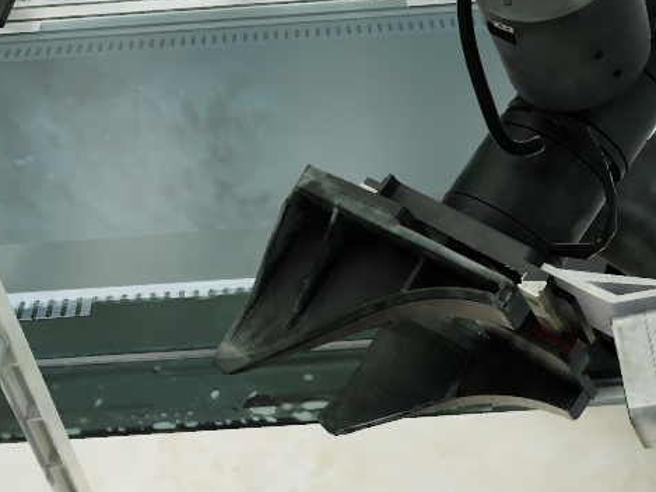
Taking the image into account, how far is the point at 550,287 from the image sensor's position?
0.329 m

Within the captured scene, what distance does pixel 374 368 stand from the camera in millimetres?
432

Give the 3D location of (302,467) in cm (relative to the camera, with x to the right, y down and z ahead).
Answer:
(-1.6, 13.9, 56.2)

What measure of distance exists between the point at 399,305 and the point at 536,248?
73 mm

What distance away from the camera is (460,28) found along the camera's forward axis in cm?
33.8

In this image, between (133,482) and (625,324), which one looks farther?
(133,482)

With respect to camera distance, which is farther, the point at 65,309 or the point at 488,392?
the point at 65,309

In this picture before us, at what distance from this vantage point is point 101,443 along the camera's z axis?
0.582 metres

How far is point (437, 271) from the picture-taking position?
1.063 feet

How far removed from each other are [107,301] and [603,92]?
43.6cm

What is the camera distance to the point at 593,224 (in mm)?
522

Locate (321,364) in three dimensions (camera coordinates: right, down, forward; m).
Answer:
(-0.005, 0.082, 0.620)

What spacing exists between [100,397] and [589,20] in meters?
0.428

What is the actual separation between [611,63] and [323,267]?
0.130 m

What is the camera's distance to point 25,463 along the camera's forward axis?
0.574 m

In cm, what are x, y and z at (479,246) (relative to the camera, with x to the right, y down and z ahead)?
(5.7, 0.0, 34.1)

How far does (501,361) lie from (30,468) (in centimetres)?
32.6

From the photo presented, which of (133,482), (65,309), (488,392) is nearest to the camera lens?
(488,392)

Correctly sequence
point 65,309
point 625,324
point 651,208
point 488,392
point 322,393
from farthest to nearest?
point 65,309, point 322,393, point 651,208, point 488,392, point 625,324

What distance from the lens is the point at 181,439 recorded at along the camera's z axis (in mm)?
581

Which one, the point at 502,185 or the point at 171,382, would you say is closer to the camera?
the point at 502,185

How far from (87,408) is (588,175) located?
385 mm

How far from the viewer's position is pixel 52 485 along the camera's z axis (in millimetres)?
479
